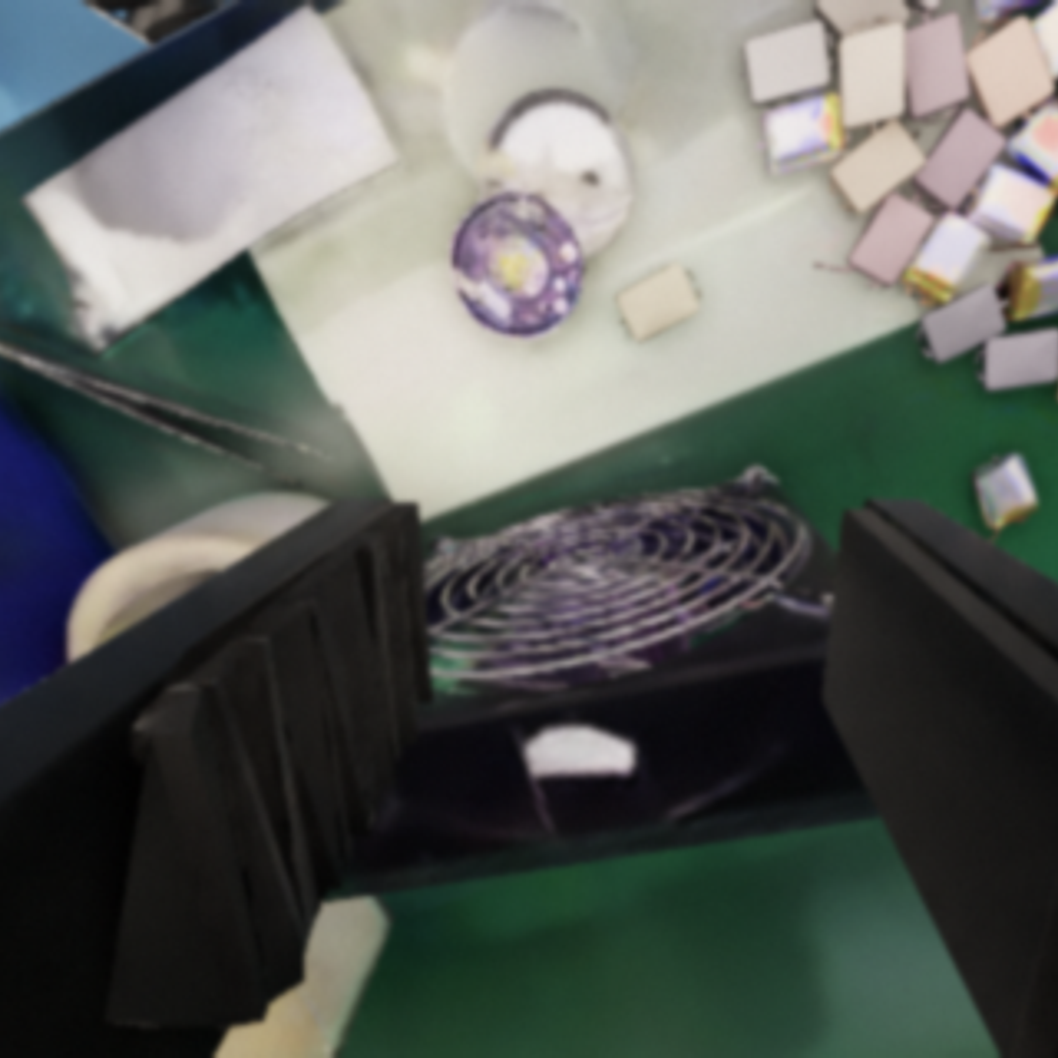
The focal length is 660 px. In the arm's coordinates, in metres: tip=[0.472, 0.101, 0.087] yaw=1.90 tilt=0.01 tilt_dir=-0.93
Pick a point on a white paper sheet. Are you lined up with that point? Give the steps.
White paper sheet: at (196, 157)
Spot straight below the gripper: (631, 416)
Error right in the picture ≈ -0.139 m
Error up in the picture ≈ 0.083 m
Picture right, in the arm's axes = (cos(yaw), sin(yaw)) = (cos(1.90), sin(1.90)) = (-0.323, 0.946)
Picture up, in the arm's axes = (-sin(yaw), cos(yaw)) = (-0.946, -0.323)
Move = error right × picture right + error up × picture up = -0.139 × (-0.323, 0.946) + 0.083 × (-0.946, -0.323) = (-0.034, -0.158) m
Target = tip + move = (0.472, 0.101) + (-0.034, -0.158) = (0.438, -0.057) m
Distance to move = √((-0.034)² + (-0.158)²) = 0.162 m
Lined up (within 0.02 m)? 0.162 ≥ 0.02, so no
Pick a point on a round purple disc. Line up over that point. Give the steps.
Round purple disc: at (520, 252)
Spot straight below the gripper: (631, 416)
Error right in the picture ≈ -0.036 m
Error up in the picture ≈ 0.053 m
Picture right, in the arm's axes = (cos(yaw), sin(yaw)) = (cos(1.90), sin(1.90)) = (-0.323, 0.946)
Picture up, in the arm's axes = (-sin(yaw), cos(yaw)) = (-0.946, -0.323)
Move = error right × picture right + error up × picture up = -0.036 × (-0.323, 0.946) + 0.053 × (-0.946, -0.323) = (-0.039, -0.051) m
Target = tip + move = (0.472, 0.101) + (-0.039, -0.051) = (0.433, 0.050) m
Distance to move = √((-0.039)² + (-0.051)²) = 0.064 m
Lined up to begin with (within 0.02 m)? 0.064 ≥ 0.02, so no
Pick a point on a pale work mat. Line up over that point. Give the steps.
Pale work mat: at (464, 67)
Spot straight below the gripper: (631, 416)
Error right in the picture ≈ -0.051 m
Error up in the picture ≈ 0.106 m
Picture right, in the arm's axes = (cos(yaw), sin(yaw)) = (cos(1.90), sin(1.90)) = (-0.323, 0.946)
Picture up, in the arm's axes = (-sin(yaw), cos(yaw)) = (-0.946, -0.323)
Move = error right × picture right + error up × picture up = -0.051 × (-0.323, 0.946) + 0.106 × (-0.946, -0.323) = (-0.084, -0.082) m
Target = tip + move = (0.472, 0.101) + (-0.084, -0.082) = (0.388, 0.019) m
Distance to move = √((-0.084)² + (-0.082)²) = 0.117 m
Lined up to begin with (within 0.02 m)? 0.117 ≥ 0.02, so no
